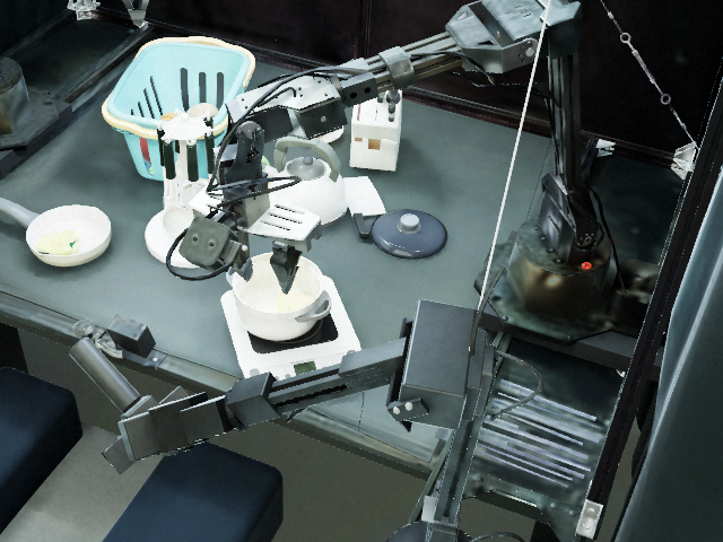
Straight-line distance, the white pan at x=92, y=244 to the dark blue pot lid at x=389, y=228: forty-three centimetres.
From the lens, the dark blue pot lid at x=389, y=228 is about one hundred forty-eight centimetres away.
The point at x=702, y=78 and the hanging kitchen utensil at x=192, y=174 are eighty-one centimetres apart.
The depth of the toy ladle at x=174, y=216 is one hundred forty-two centimetres.
The camera's distance to the white pan at x=92, y=244 comes out to one hundred forty-three centimetres.
Measured from the camera, the hanging kitchen utensil at x=192, y=174 is one hundred thirty-four centimetres away.
